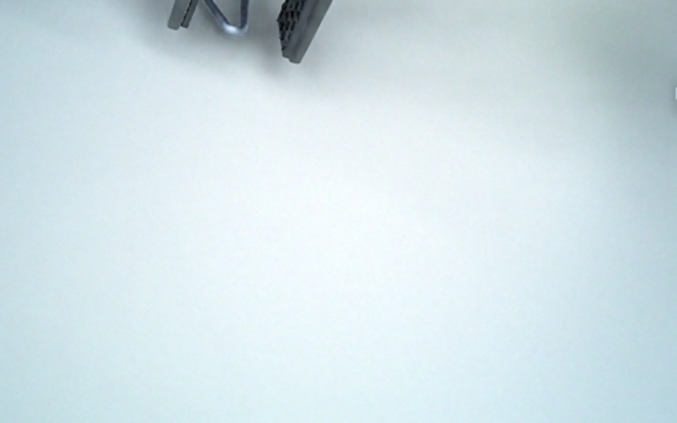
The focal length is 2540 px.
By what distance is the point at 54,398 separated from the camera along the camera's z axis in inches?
29.11

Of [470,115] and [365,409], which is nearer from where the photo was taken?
[365,409]

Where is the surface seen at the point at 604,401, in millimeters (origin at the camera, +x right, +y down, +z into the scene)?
(85, 60, 807)

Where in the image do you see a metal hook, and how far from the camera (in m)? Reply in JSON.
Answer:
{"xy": [232, 29], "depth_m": 0.839}

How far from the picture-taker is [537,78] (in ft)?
2.888

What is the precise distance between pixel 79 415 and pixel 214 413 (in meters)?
0.042

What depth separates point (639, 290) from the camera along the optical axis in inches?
33.03

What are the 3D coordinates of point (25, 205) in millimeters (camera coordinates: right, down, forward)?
(-96, -2, 776)

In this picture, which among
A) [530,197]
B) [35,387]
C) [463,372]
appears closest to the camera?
[35,387]

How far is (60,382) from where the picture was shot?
0.743 metres

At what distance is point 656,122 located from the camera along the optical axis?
0.887 metres

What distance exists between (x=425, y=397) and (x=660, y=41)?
0.642 ft

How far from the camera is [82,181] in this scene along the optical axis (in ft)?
2.588

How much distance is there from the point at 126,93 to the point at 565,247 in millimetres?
154

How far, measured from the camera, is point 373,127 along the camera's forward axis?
2.762 ft

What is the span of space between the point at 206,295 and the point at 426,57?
13.8cm

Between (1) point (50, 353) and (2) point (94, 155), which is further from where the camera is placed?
(2) point (94, 155)

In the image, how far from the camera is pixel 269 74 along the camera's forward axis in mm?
840
